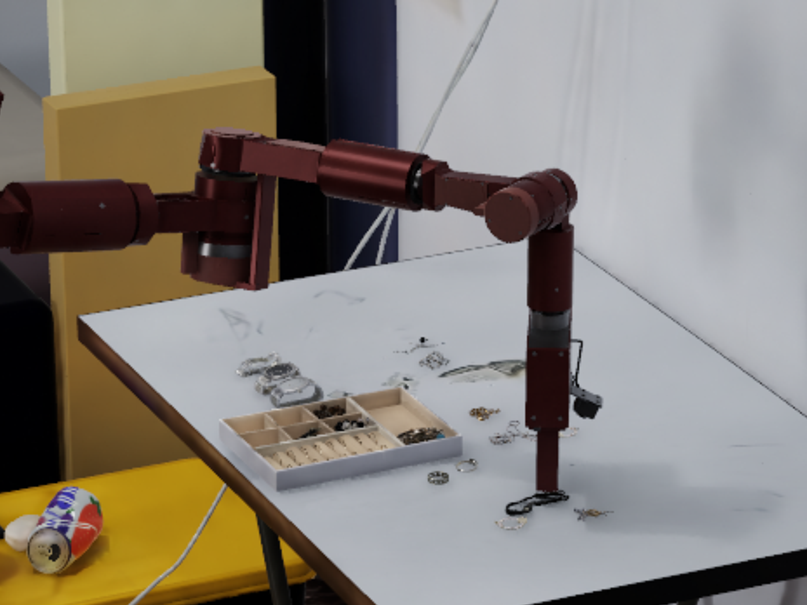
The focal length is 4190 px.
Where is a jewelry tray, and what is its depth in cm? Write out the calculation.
Location: (280, 423)
Edge pixels: (238, 457), (443, 419)
Size in the image = sqrt((443 - 238)^2 + (457 - 419)^2) = 208 px
Real size: about 22.5 cm
Depth = focal length * real size / size in the image = 4190 * 22.5 / 208 = 453.2 cm
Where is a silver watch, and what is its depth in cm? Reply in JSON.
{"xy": [300, 385], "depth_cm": 451.9}
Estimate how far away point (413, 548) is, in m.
4.192
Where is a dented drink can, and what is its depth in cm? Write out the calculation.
Location: (54, 551)
Edge pixels: (41, 516), (88, 547)
Size in the image = sqrt((88 - 41)^2 + (547 - 516)^2) = 56 px
Real size: about 7.0 cm
Depth = focal length * real size / size in the image = 4190 * 7.0 / 56 = 523.8 cm
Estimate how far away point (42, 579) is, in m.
5.075
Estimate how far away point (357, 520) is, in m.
4.255
